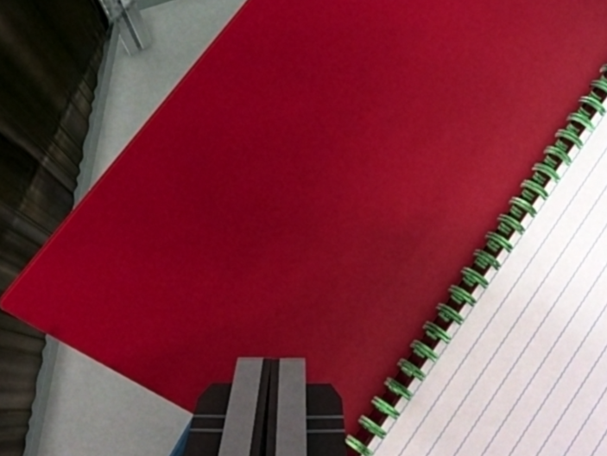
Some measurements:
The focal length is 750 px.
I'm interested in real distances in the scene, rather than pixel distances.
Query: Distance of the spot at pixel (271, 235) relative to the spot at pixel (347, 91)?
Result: 3.9 cm
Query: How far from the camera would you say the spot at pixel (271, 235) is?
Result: 18.4 cm
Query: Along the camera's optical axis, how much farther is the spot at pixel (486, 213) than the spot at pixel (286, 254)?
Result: 8.5 cm
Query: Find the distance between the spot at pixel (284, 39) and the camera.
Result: 15.9 cm
